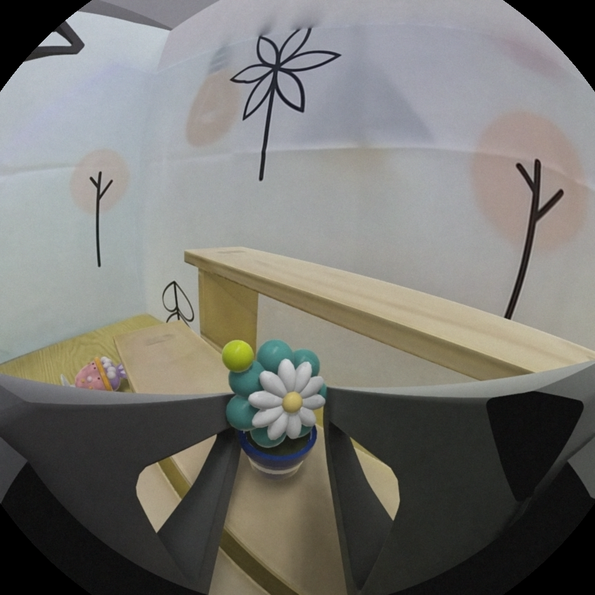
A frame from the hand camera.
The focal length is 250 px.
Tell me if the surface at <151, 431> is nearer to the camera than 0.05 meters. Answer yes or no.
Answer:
Yes
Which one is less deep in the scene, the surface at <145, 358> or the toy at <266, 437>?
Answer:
The toy at <266, 437>
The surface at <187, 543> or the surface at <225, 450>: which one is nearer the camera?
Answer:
The surface at <187, 543>
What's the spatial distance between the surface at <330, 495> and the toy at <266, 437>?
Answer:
0.04 meters
